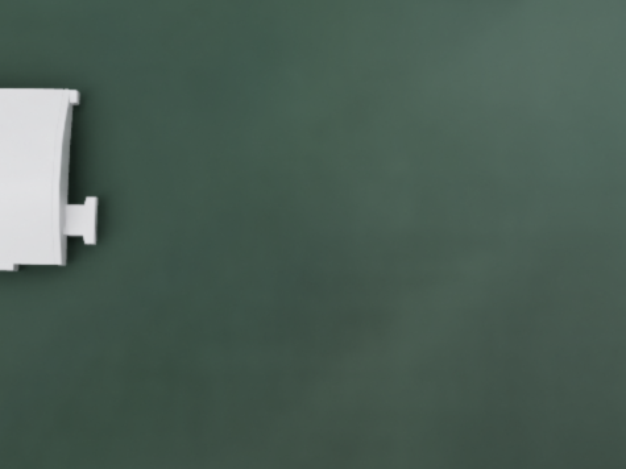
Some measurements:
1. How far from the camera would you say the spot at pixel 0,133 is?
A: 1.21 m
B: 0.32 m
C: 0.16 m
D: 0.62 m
C
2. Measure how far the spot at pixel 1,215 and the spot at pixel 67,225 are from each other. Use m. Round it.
0.01 m.
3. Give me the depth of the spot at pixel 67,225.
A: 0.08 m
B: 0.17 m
B
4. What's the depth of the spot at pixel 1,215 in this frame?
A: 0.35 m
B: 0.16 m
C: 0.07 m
B
